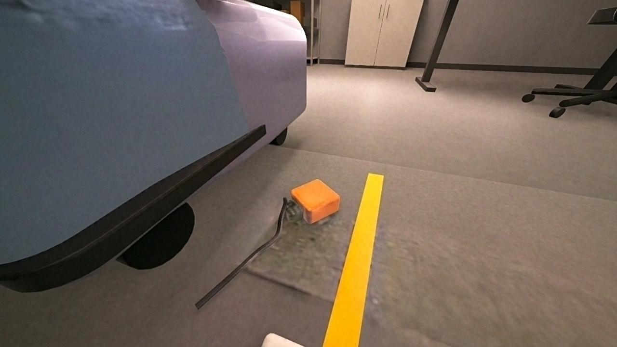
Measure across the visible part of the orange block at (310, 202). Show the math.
True size: about 9.1 cm
Edges: (302, 185), (319, 219)
Size in the image = sqrt((319 - 302)^2 + (219 - 185)^2) = 38 px
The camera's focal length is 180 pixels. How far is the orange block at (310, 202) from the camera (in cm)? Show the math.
Depth = focal length * true size / size in the image = 180 * 9.1 / 38 = 43.1 cm
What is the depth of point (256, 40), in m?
0.341
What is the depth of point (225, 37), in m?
0.281
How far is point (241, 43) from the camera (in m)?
0.311
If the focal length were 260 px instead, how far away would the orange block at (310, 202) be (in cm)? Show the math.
Depth = focal length * true size / size in the image = 260 * 9.1 / 38 = 62.3 cm
